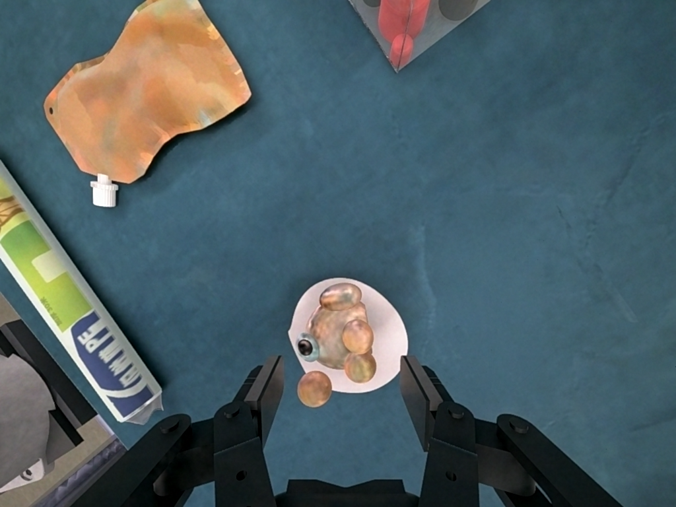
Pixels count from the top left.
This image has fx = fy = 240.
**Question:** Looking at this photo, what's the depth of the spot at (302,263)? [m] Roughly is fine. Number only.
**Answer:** 0.22

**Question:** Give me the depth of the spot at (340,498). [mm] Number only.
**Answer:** 60

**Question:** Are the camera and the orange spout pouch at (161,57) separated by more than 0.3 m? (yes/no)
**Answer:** No

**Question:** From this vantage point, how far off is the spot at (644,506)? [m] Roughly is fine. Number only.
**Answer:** 0.22

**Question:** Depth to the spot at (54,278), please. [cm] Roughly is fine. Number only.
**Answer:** 22

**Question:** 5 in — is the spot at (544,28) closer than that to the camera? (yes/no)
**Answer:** No

